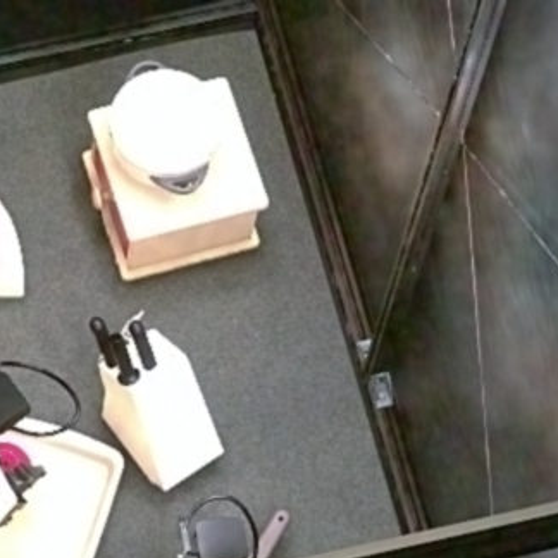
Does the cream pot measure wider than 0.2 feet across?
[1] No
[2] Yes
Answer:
2
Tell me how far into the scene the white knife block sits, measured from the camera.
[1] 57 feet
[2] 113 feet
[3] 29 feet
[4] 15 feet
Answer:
4
